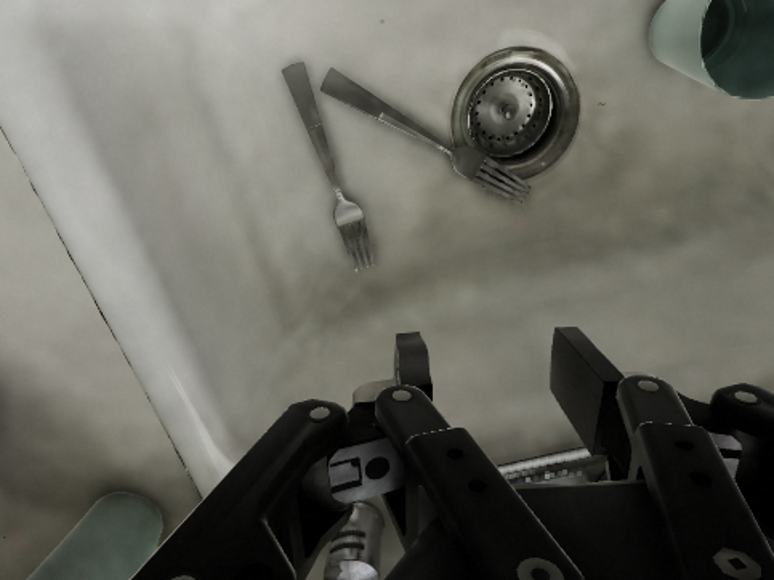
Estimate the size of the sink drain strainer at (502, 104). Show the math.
Physical span ≈ 7.4 cm
Opposite edges: (482, 84), (538, 140)
Apparent span = √((538 − 482)² + (140 − 84)²) = 79 px
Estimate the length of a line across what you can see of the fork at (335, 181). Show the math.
Physical span ≈ 18.5 cm
Opposite edges: (294, 64), (366, 265)
Apparent span = √((366 − 294)² + (265 − 64)²) = 214 px
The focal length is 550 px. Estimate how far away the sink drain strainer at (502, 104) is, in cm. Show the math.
Depth = focal length × physical span ÷ apparent span = 550 × 7.4 ÷ 79 = 51.5 cm
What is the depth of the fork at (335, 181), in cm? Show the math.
Depth = focal length × physical span ÷ apparent span = 550 × 18.5 ÷ 214 = 47.5 cm
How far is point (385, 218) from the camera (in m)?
0.523
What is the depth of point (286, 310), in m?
0.530
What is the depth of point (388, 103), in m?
0.480
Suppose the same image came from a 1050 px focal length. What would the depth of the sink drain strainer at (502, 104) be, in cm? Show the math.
Depth = focal length × physical span ÷ apparent span = 1050 × 7.4 ÷ 79 = 98.4 cm
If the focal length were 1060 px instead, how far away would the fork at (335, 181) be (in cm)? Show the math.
Depth = focal length × physical span ÷ apparent span = 1060 × 18.5 ÷ 214 = 91.6 cm
